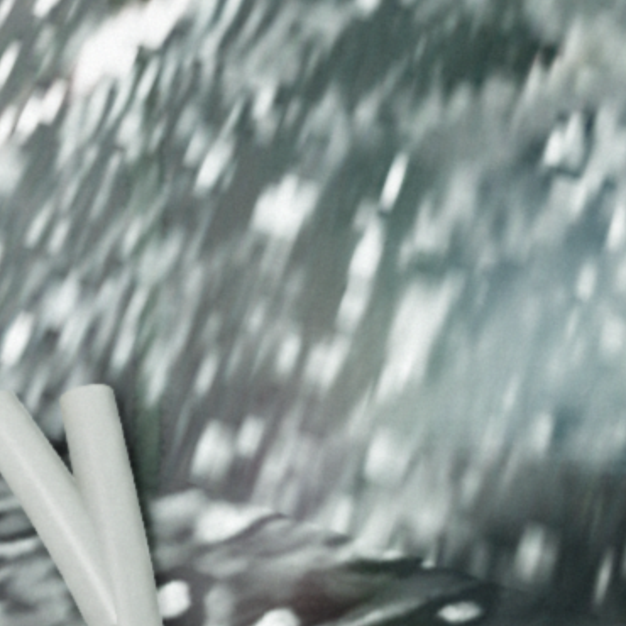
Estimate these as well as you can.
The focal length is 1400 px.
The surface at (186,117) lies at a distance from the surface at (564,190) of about 0.05 m.
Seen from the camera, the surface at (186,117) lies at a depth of 0.18 m.
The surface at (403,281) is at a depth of 0.18 m.
